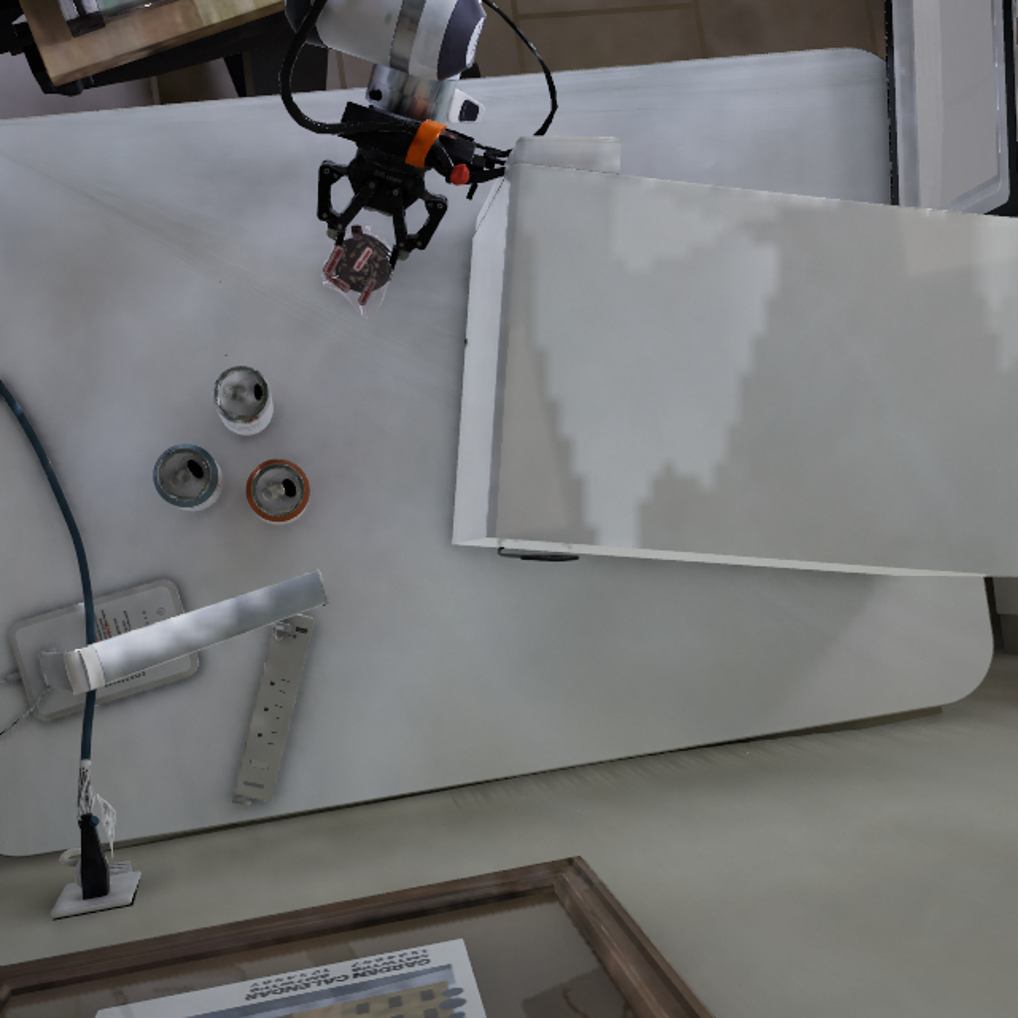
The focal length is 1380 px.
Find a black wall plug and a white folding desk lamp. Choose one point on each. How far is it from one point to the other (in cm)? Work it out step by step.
Black wall plug: pixel (93, 883), depth ~ 126.3 cm
White folding desk lamp: pixel (158, 627), depth ~ 120.3 cm
Offset in the image plane ~ 25.1 cm
Depth offset = 126.3 - 120.3 = 6.0 cm
Distance = sqrt(offset in the image plane**2 + depth offset**2) = sqrt(25.1**2 + 6.0**2) = 25.8 cm
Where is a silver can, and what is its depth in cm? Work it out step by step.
Location: (245, 411)
Opposite edges: (218, 413), (270, 387)
Size in pixels = sqrt((270 - 218)**2 + (413 - 387)**2) = 58 px
True size ~ 5.9 cm
Distance = focal length * true size / size in pixels = 1380 * 5.9 / 58 = 140.4 cm
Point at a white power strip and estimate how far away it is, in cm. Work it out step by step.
Location: (269, 737)
Opposite edges: (254, 705), (292, 714)
Size in pixels = sqrt((292 - 254)**2 + (714 - 705)**2) = 39 px
True size ~ 4.2 cm
Distance = focal length * true size / size in pixels = 1380 * 4.2 / 39 = 148.6 cm
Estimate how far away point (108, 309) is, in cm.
151.2
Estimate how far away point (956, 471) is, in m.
1.324
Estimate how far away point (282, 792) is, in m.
1.520
